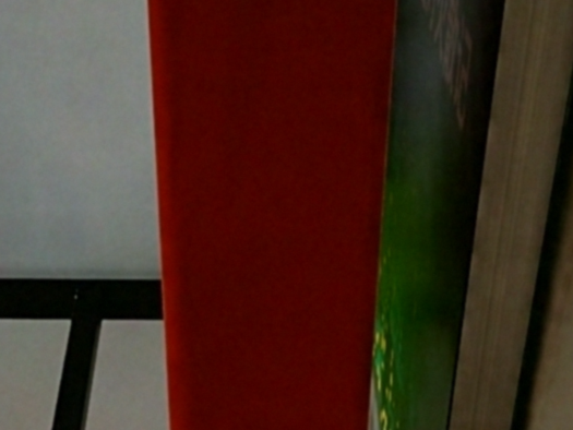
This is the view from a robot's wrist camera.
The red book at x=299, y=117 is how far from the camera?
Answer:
10.8 cm
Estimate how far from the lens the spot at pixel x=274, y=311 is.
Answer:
11.9 cm
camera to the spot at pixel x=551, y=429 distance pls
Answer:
16.8 cm
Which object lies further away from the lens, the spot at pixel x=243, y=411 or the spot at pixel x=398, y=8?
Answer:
The spot at pixel x=398, y=8
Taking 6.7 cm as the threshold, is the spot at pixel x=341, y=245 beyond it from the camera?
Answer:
Yes
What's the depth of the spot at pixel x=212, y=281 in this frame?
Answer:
11.7 cm
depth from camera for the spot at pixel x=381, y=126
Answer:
10.9 cm
